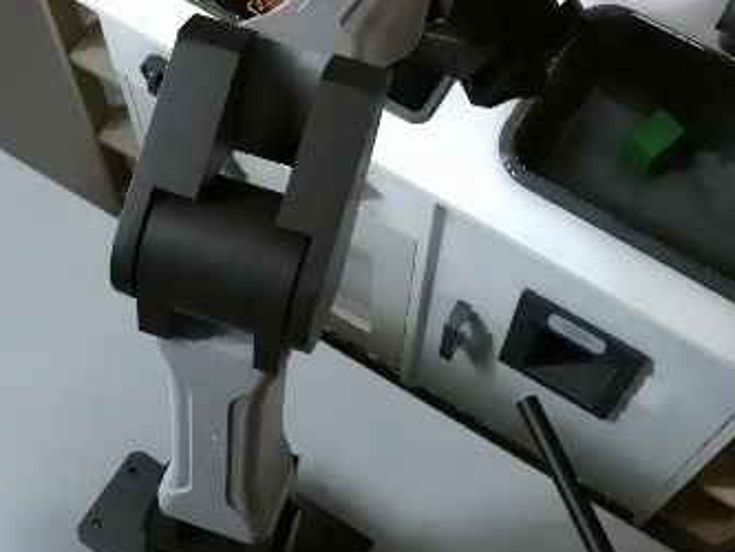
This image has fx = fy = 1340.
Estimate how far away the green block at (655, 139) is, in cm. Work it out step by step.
Physical size ≈ 4.9 cm
Edges: (630, 165), (674, 121)
Size in the image = √((674 - 630)² + (165 - 121)²) = 62 px
Distance = focal length × physical size / size in the image = 1340 × 4.9 / 62 = 105.9 cm
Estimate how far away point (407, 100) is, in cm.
102.8
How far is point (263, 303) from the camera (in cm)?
55.2
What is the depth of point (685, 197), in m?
1.059
